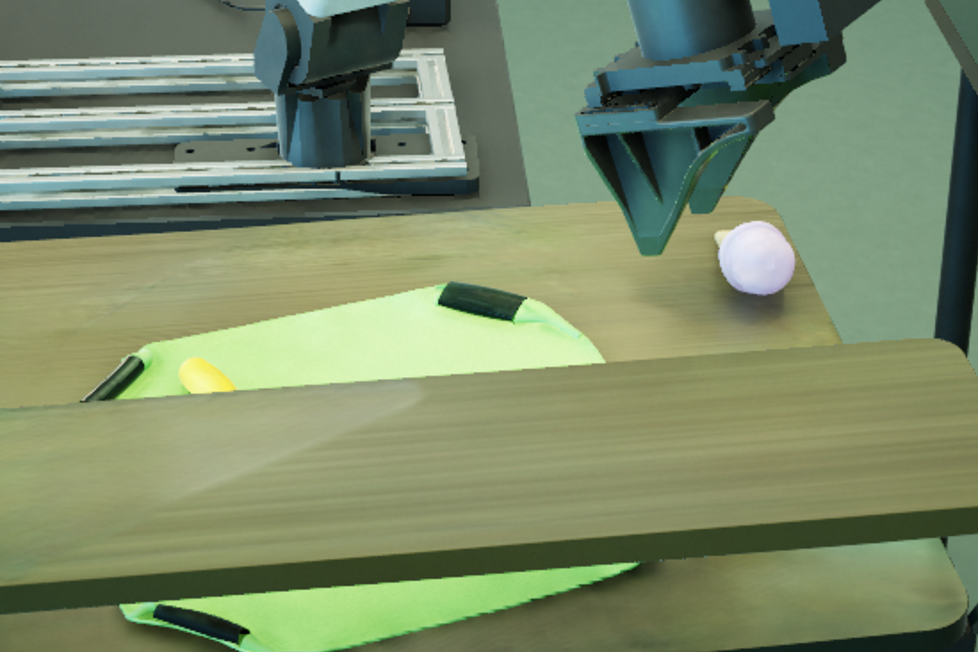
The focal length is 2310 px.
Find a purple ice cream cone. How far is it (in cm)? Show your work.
Location: (756, 244)
Opposite edges: (749, 222), (764, 293)
Apparent size = √((764 - 749)² + (293 - 222)²) = 73 px
Physical size ≈ 4.3 cm
Depth = focal length · physical size / apparent size = 2310 · 4.3 / 73 = 136.1 cm
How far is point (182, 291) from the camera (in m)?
1.317
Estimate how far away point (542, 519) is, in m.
0.913
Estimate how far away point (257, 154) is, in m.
1.528
